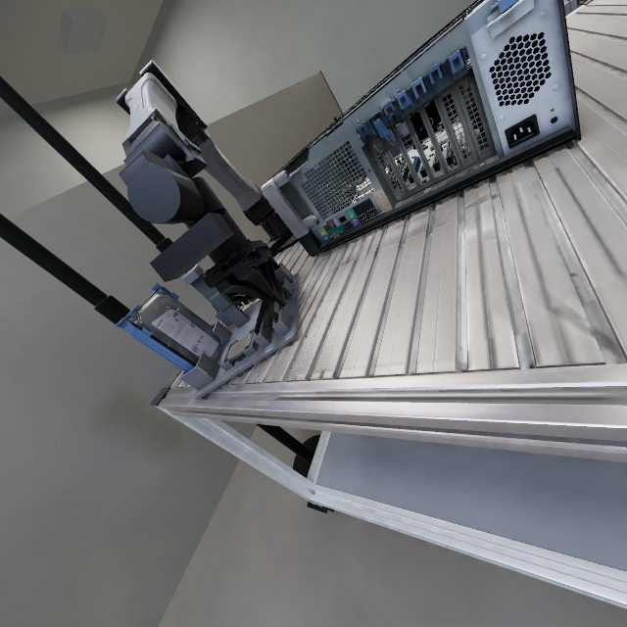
Check which of the grey parts holder seen at column 269, row 340 and pixel column 227, row 154 is farther from the camera.
Pixel column 227, row 154.
Check which of pixel column 549, row 360 and the hard drive seen at column 169, row 333 is farther from the camera.
The hard drive seen at column 169, row 333.
Check which of pixel column 217, row 271 and pixel column 204, row 312 is farther from the camera.
Pixel column 204, row 312.
